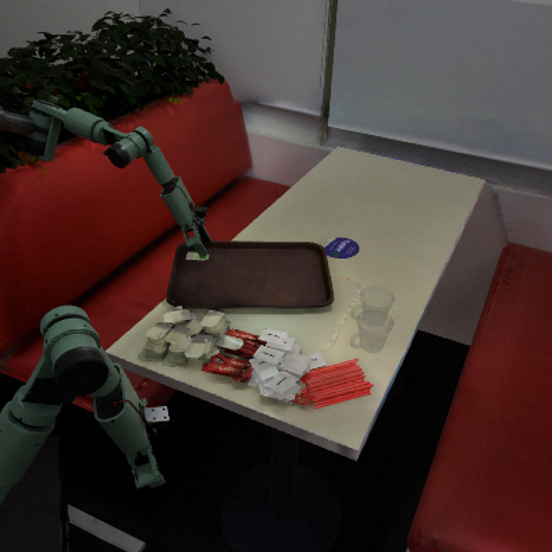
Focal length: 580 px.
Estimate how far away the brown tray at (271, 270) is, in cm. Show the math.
True size ≈ 41.9 cm
Edge pixels: (171, 274), (330, 274)
Size in the image = 330 - 171 = 159 px
Depth = focal length · true size / size in the image = 580 · 41.9 / 159 = 152.8 cm
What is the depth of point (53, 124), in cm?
148.3
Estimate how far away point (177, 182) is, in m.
1.49
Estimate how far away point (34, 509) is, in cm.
150.3
